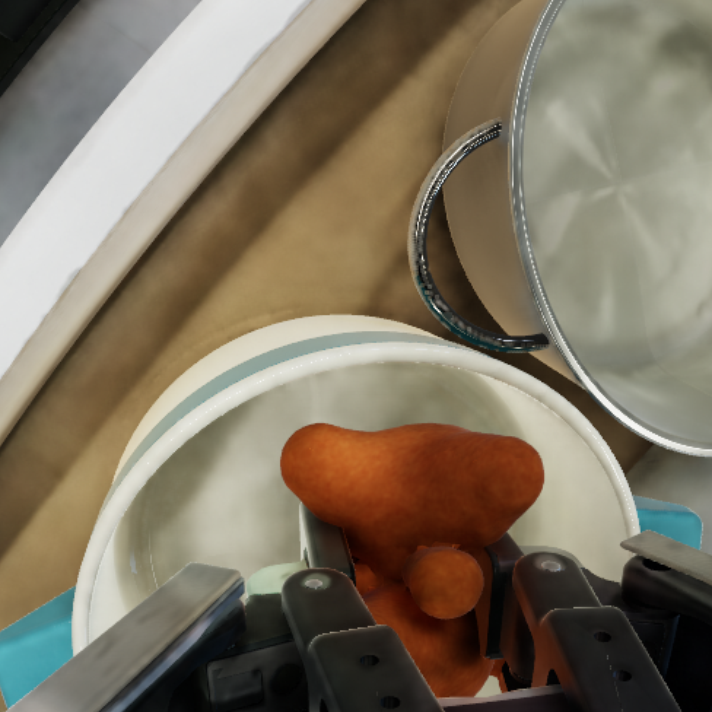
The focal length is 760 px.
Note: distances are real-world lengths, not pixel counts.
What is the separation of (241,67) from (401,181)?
88 millimetres

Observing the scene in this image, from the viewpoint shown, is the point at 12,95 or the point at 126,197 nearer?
the point at 126,197

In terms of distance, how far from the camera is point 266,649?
109mm

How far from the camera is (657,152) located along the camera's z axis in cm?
20.5

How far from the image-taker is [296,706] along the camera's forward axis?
0.374ft

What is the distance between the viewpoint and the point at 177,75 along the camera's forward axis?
10.3cm

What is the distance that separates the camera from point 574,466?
0.169 m

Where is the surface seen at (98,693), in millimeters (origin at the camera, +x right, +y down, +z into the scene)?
(-31, 40, 81)

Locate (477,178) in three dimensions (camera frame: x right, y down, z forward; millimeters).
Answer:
(26, -38, 157)

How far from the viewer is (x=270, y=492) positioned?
194mm

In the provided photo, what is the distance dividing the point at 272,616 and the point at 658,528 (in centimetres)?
9.2

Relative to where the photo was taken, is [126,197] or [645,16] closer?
[126,197]

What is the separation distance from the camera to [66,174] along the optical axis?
103 millimetres

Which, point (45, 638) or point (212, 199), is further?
point (212, 199)

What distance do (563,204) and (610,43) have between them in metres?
0.049

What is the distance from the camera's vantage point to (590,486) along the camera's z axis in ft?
0.541

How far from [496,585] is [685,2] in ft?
0.547

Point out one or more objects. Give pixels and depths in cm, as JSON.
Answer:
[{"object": "silver metal pot", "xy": [603, 117], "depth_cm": 19.9}]
